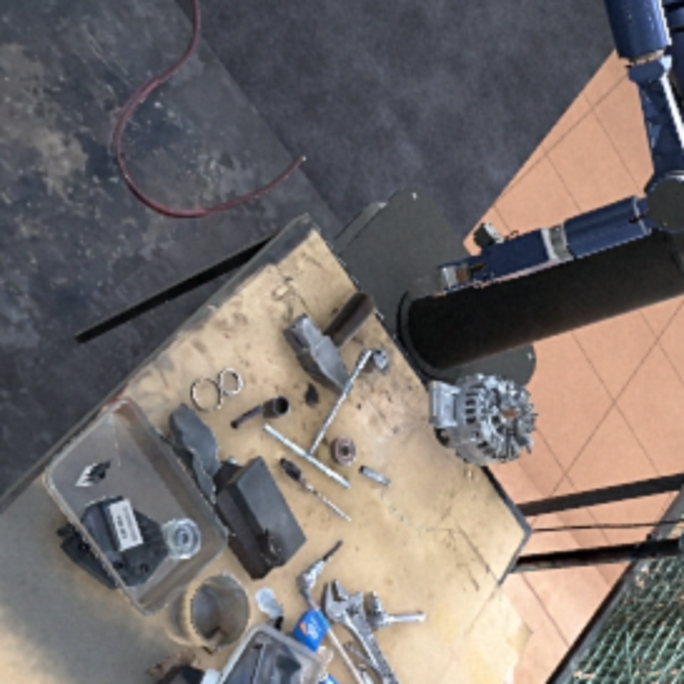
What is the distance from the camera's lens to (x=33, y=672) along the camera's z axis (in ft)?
4.202

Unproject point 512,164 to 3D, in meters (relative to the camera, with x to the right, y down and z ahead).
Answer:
(0.475, -0.496, 3.198)

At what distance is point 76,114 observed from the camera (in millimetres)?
2299

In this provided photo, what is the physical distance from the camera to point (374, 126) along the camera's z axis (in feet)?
9.411

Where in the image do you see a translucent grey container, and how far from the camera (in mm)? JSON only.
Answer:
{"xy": [226, 612], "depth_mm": 1412}

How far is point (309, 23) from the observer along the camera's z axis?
2806 mm

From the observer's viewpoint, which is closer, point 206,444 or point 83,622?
point 83,622

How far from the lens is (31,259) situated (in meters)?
2.161

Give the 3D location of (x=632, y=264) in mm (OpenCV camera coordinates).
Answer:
(459, -123, 1806)

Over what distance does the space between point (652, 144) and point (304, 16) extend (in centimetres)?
166.7

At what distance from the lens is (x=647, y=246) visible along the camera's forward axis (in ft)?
5.841

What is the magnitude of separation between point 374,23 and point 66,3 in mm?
897

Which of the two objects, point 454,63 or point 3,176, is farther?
point 454,63

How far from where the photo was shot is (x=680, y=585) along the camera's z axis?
191.9 cm

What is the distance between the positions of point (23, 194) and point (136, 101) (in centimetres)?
34.4

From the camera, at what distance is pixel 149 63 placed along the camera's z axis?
96.26 inches

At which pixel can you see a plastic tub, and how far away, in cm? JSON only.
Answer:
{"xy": [119, 429], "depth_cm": 141.4}

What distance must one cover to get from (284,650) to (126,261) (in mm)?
1046

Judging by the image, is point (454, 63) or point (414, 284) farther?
point (454, 63)

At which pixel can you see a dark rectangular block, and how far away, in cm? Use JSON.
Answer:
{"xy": [254, 504], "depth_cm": 145.0}
